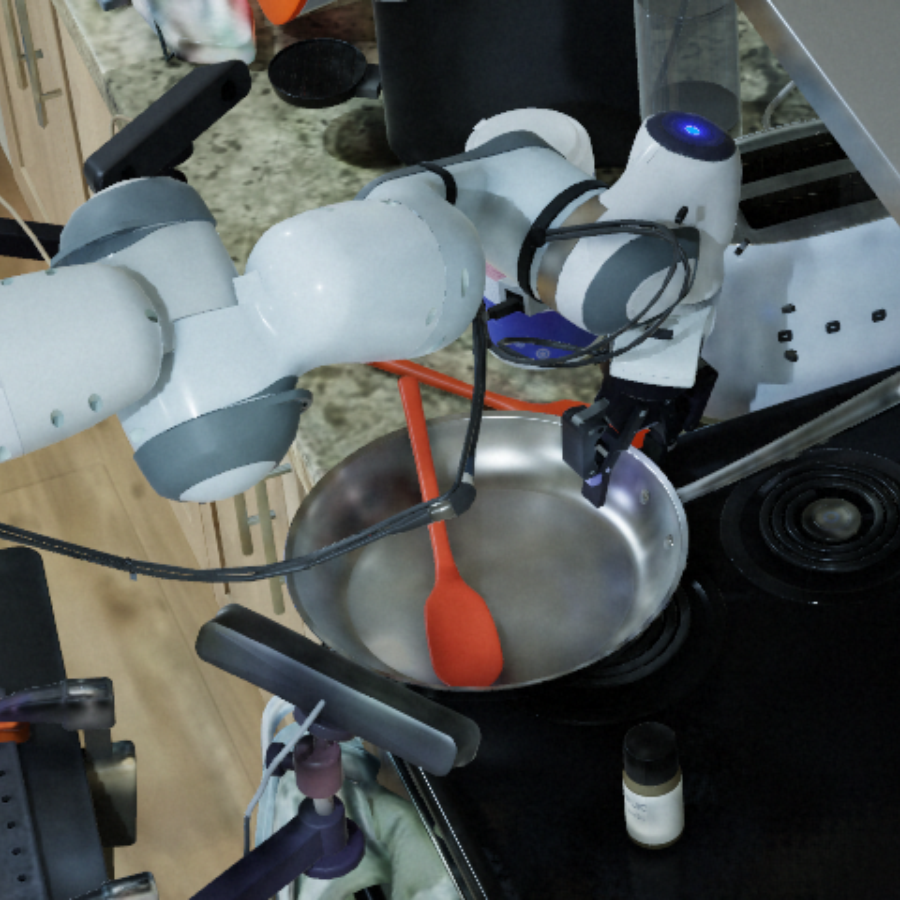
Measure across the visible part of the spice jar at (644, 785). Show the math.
Real size ~ 4.2 cm
Edge pixels: (624, 787), (682, 784)
Size in pixels = sqrt((682 - 624)**2 + (787 - 784)**2) = 58 px
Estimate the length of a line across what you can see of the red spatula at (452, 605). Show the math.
Real size ~ 4.8 cm
Edge pixels: (423, 613), (483, 598)
Size in pixels = sqrt((483 - 423)**2 + (613 - 598)**2) = 62 px
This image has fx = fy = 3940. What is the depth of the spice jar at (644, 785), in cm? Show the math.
Depth = focal length * real size / size in pixels = 3940 * 4.2 / 58 = 285.3 cm
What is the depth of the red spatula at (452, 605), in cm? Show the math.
Depth = focal length * real size / size in pixels = 3940 * 4.8 / 62 = 305.0 cm
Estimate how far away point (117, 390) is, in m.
2.481
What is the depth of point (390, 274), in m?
2.583
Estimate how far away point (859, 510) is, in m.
3.125
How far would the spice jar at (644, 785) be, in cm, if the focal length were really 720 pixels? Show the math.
Depth = focal length * real size / size in pixels = 720 * 4.2 / 58 = 52.1 cm
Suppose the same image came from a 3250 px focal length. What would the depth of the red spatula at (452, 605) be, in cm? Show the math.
Depth = focal length * real size / size in pixels = 3250 * 4.8 / 62 = 251.6 cm
